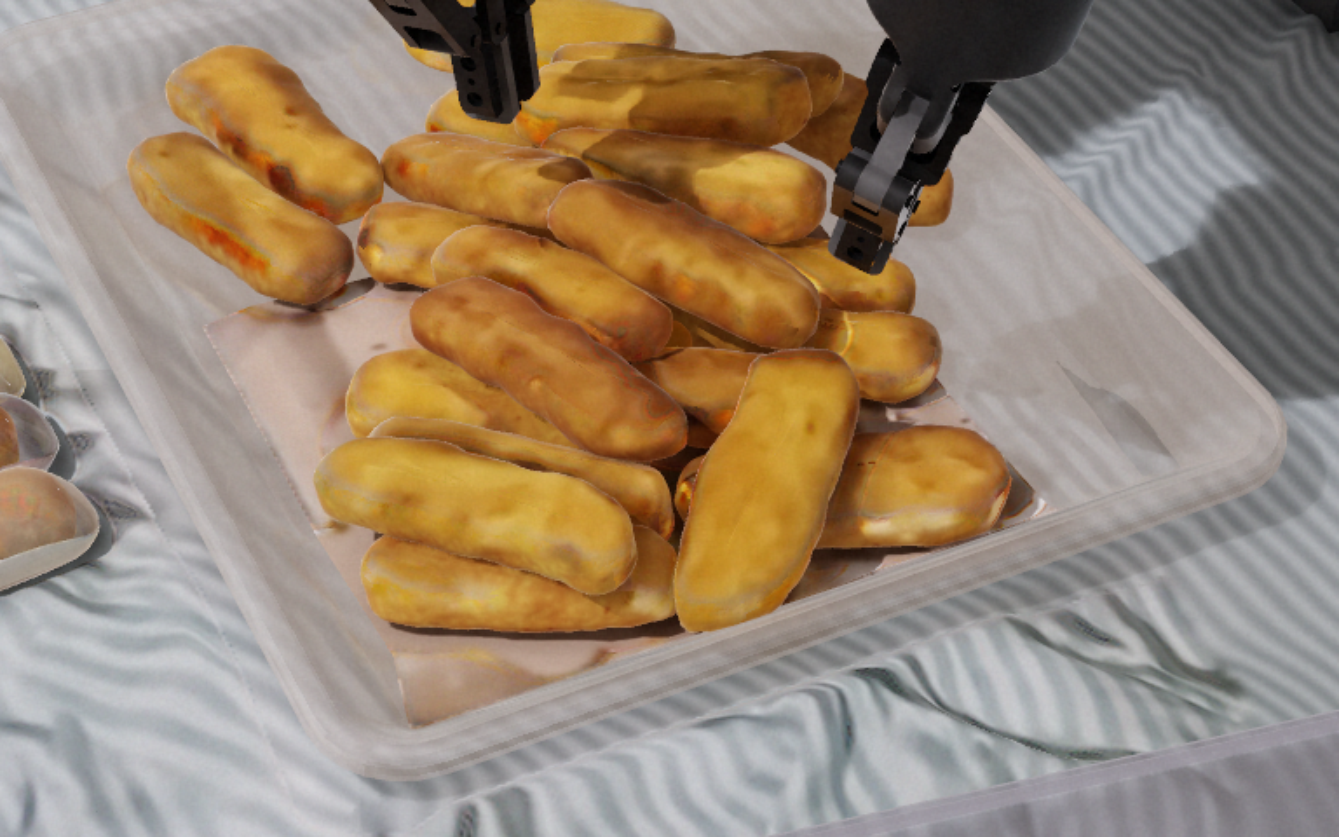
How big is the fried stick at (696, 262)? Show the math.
Physical size ≈ 11.0 cm
Edges: (558, 193), (817, 323)
Size in the image = √((817 − 558)² + (323 − 193)²) = 290 px
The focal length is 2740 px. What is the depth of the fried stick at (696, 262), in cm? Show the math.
Depth = focal length × physical size ÷ size in the image = 2740 × 11.0 ÷ 290 = 103.9 cm
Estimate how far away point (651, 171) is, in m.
1.081
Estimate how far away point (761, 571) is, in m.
0.945
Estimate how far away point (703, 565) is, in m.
0.946
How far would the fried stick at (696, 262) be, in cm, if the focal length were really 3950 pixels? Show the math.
Depth = focal length × physical size ÷ size in the image = 3950 × 11.0 ÷ 290 = 149.8 cm
